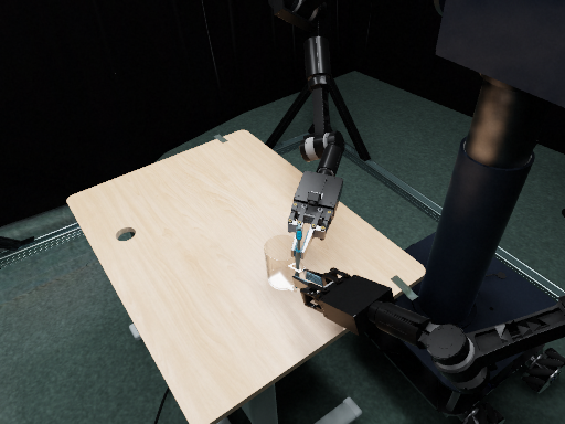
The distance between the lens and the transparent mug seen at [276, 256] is 1.00 m.
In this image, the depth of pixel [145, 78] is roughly 2.29 m.
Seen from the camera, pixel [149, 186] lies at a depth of 1.27 m.
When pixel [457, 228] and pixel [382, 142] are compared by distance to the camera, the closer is pixel [457, 228].
